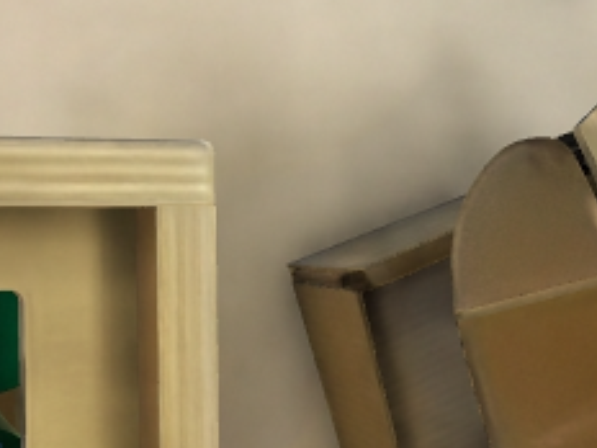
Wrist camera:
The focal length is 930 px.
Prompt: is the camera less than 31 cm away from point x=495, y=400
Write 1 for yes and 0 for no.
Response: 1

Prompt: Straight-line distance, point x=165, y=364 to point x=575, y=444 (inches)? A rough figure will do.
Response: The distance is about 5 in.

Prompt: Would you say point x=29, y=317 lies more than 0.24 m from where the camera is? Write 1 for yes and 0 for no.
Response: 0

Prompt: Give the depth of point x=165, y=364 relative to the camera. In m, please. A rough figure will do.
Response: Looks like 0.14 m.

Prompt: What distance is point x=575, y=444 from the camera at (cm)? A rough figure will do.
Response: Roughly 22 cm from the viewpoint.

